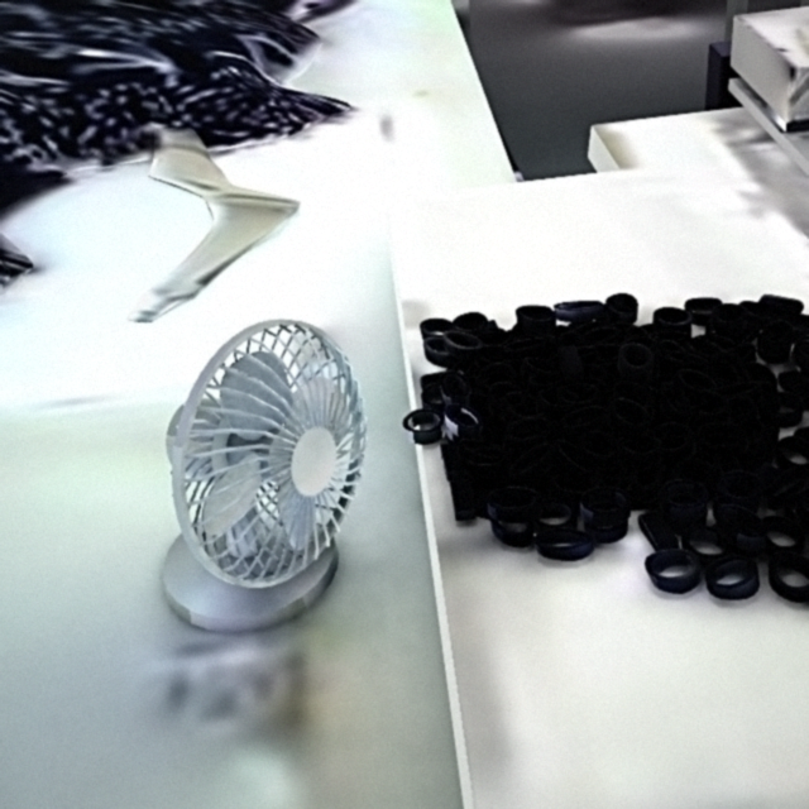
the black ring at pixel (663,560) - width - 0.034 m
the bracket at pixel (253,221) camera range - 1.336 m
